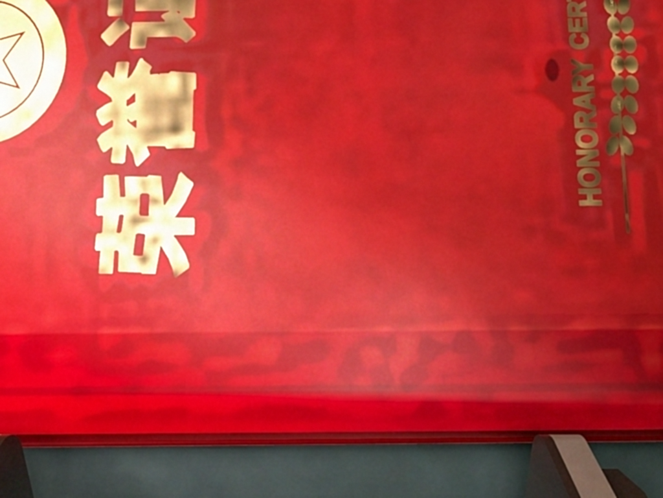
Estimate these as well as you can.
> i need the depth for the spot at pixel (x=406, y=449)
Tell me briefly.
Around 13.3 cm.
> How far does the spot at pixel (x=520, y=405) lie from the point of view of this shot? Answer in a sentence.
The spot at pixel (x=520, y=405) sits about 12.6 cm away.
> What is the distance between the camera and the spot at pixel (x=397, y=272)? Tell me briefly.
Estimated at 13.0 cm.
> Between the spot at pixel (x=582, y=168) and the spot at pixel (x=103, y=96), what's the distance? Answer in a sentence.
The distance is about 9.9 cm.
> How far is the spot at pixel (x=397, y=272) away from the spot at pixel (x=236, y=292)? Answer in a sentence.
I get 3.2 cm.
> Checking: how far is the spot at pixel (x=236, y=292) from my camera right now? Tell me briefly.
Estimated at 12.9 cm.
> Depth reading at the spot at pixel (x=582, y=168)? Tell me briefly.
13.3 cm.
